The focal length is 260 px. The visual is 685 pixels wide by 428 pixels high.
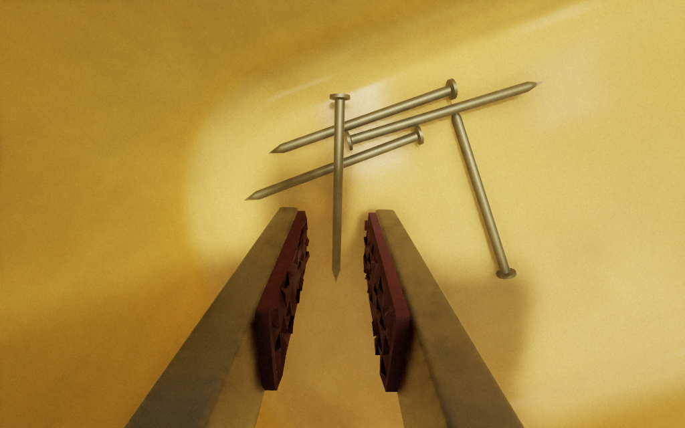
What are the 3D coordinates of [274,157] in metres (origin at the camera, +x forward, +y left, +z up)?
(0.083, 0.022, 0.018)

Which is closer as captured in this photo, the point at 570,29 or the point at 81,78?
the point at 81,78

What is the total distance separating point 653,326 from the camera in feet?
0.309

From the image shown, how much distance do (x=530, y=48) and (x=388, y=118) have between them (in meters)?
0.047

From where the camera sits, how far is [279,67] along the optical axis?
7.1cm

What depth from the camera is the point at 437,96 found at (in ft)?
0.250

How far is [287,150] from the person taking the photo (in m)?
0.080

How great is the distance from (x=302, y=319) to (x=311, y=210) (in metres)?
0.040

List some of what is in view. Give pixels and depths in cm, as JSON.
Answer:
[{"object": "grey nail", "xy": [476, 184], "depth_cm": 8.2}]

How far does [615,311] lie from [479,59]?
0.102 meters

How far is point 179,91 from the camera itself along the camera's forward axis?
0.191 feet

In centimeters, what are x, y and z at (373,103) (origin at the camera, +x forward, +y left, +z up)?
(8.0, -1.0, 3.5)

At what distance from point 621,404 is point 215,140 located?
0.165 m

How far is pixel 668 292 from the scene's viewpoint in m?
0.092

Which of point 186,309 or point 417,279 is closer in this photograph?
point 417,279

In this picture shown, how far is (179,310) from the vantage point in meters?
0.068

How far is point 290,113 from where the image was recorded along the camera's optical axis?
3.16 inches

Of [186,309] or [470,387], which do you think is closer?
[470,387]
